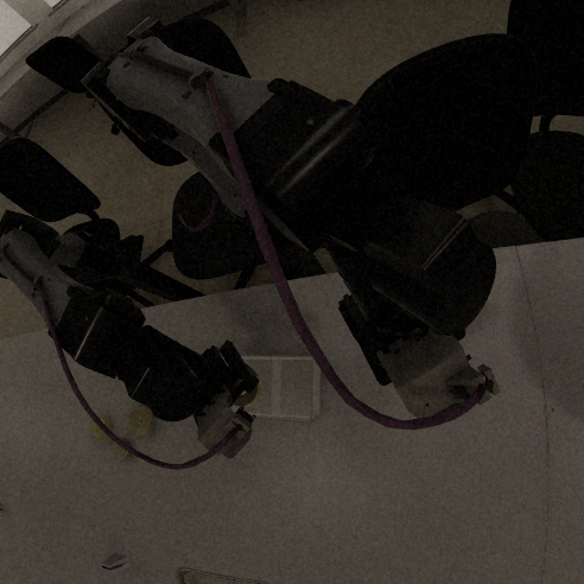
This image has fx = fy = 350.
1. When you look at this photo, can you tell me which of the two, the black chair at [57, 194] or the cable slot cover at [201, 579], is positioned farther away from the camera that took it?
the black chair
2. Next, the distance between the cable slot cover at [201, 579] and the spot at pixel [229, 519].
approximately 192 millimeters
3. So how far is the spot at pixel [89, 331] from the black chair at [57, 194]?
approximately 1281 millimeters
4. The spot at pixel [229, 519] is how far from the camera?
approximately 558 millimeters
